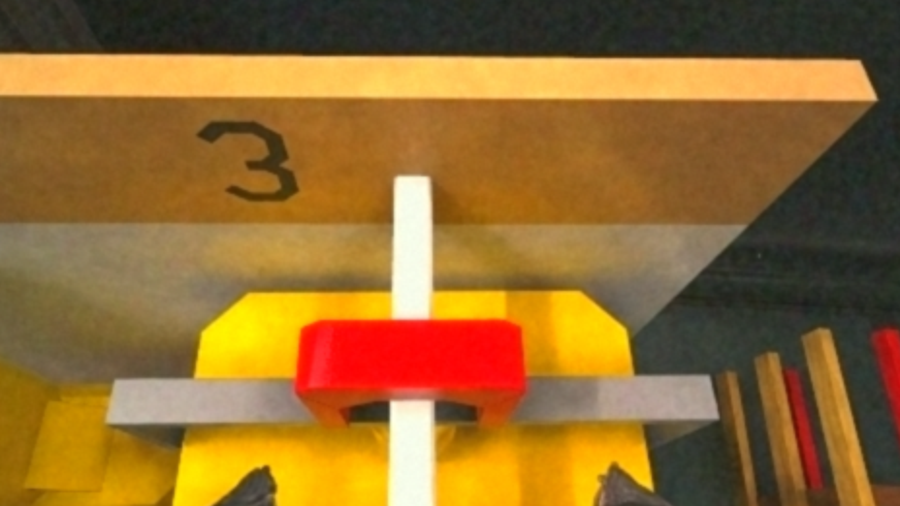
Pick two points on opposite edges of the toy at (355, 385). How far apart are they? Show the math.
True size ≈ 13.5 cm
Edges: (112, 386), (711, 384)
Apparent size = √((711 − 112)² + (386 − 384)²) = 599 px
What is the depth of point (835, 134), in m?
0.120
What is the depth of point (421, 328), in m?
0.106
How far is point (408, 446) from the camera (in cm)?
10.6
